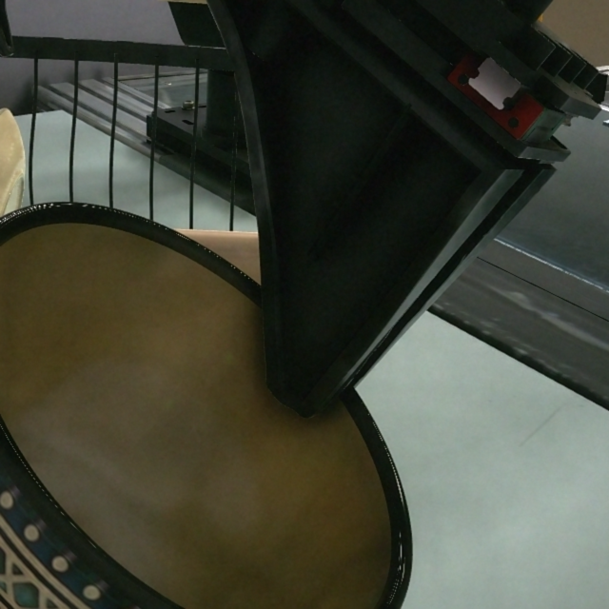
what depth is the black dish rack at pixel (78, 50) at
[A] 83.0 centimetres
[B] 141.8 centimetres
[A] 83.0 centimetres
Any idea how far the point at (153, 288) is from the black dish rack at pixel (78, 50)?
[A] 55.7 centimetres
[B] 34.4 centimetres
[A] 55.7 centimetres
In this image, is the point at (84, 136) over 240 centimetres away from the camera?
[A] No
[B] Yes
[A] No
